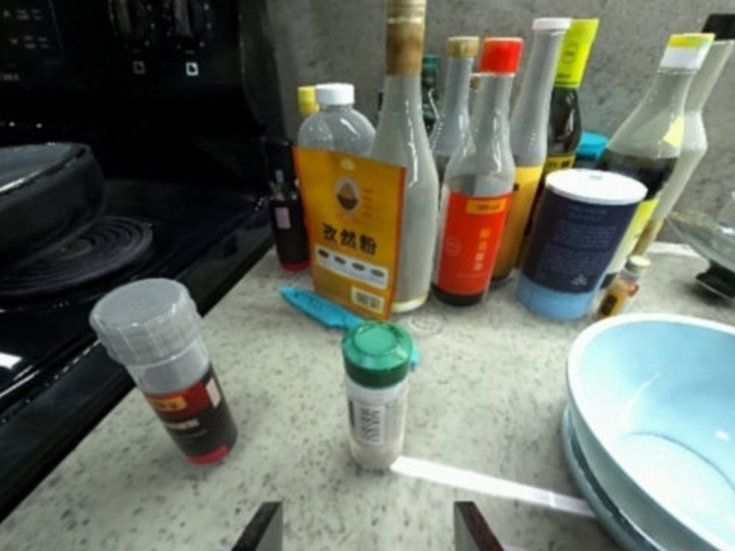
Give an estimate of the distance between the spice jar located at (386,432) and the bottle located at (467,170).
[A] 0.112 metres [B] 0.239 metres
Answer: [B]
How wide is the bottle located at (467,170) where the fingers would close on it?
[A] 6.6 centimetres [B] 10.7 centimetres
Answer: [A]
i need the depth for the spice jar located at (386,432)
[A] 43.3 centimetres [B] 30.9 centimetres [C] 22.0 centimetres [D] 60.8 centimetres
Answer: [C]
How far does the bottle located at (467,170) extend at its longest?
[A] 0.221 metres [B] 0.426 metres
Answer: [A]
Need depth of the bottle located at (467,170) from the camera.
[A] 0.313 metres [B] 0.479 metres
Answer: [A]
